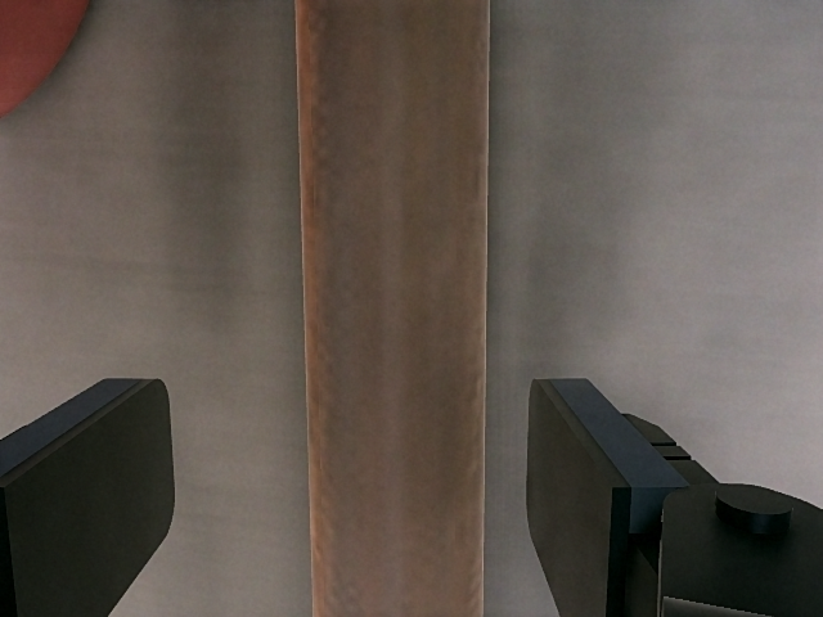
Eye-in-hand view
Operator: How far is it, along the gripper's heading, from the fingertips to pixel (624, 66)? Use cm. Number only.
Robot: 2.3
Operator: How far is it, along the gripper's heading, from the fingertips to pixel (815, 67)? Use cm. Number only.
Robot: 1.8
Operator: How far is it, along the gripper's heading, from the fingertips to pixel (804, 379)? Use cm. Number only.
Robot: 1.7
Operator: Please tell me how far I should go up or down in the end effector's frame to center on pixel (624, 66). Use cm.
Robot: 5.3 up
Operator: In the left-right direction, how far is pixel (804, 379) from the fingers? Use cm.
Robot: 6.9 right
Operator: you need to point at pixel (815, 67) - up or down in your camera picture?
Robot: up
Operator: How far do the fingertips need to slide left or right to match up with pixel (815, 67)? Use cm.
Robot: 6.7 right
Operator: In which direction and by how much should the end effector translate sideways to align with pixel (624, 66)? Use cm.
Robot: 4.1 right
